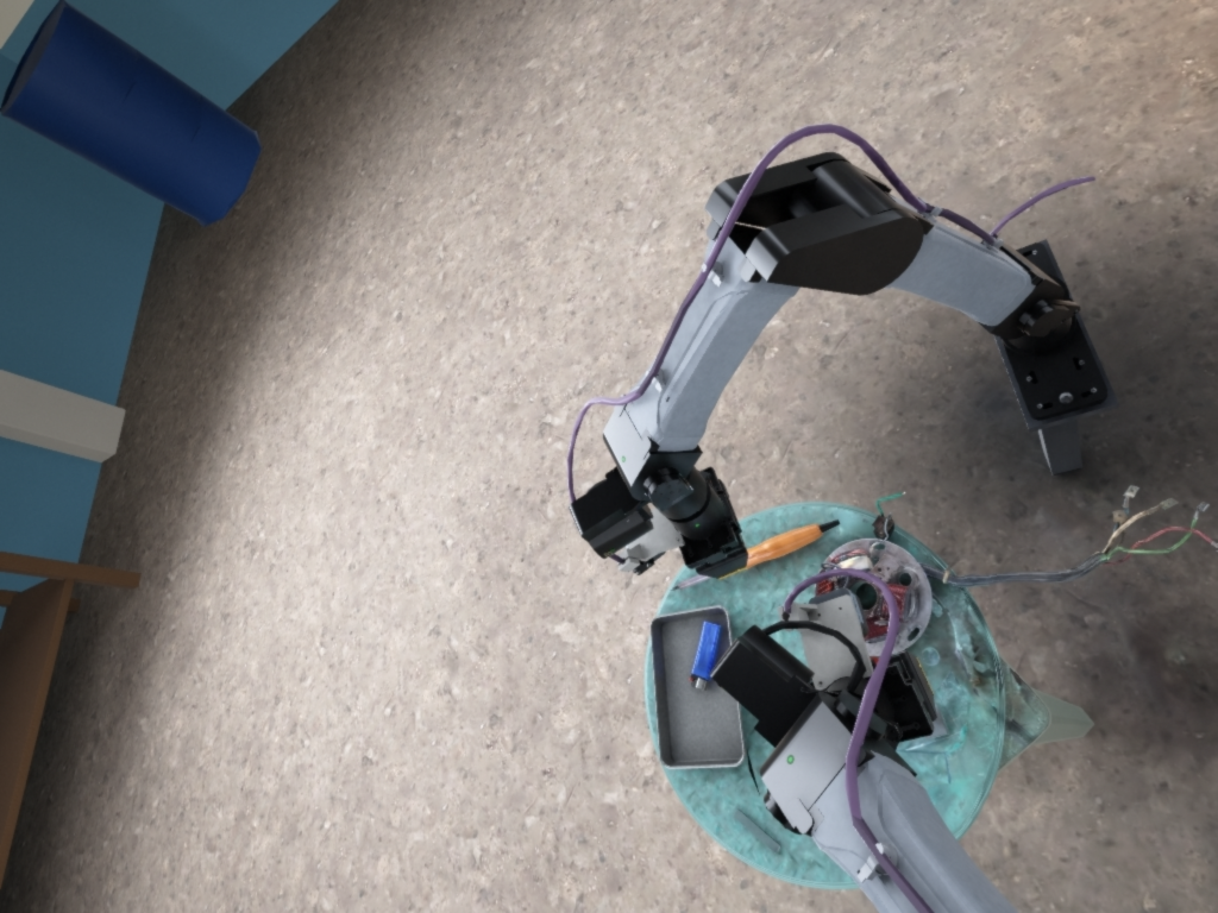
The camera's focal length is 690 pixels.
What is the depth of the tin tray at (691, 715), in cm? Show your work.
Actual size ≈ 18.5 cm
Opposite edges: (689, 610), (704, 767)
Size in pixels = √((704 - 689)² + (767 - 610)²) = 158 px
Depth = focal length · actual size / size in pixels = 690 · 18.5 / 158 = 80.8 cm
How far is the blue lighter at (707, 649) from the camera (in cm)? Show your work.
Actual size ≈ 8.0 cm
Opposite edges: (697, 688), (714, 624)
Size in pixels = √((714 - 697)² + (688 - 624)²) = 66 px
Depth = focal length · actual size / size in pixels = 690 · 8.0 / 66 = 83.6 cm
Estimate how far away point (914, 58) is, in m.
1.510
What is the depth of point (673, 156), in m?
1.842
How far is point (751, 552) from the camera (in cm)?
85.6
